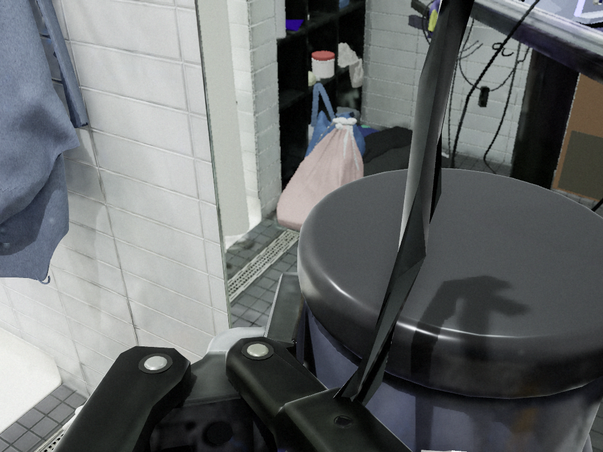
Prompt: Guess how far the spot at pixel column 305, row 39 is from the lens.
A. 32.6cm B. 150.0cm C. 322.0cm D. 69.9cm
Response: D. 69.9cm

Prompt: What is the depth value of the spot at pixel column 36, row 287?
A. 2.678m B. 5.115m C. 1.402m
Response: C. 1.402m

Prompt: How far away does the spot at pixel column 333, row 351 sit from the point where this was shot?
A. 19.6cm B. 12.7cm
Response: B. 12.7cm

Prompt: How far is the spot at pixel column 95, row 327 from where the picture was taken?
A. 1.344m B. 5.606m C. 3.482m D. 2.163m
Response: A. 1.344m

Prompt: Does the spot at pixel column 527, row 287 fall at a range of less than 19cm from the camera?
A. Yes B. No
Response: A. Yes

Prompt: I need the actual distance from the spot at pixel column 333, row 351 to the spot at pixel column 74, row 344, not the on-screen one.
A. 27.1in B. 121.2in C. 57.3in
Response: C. 57.3in

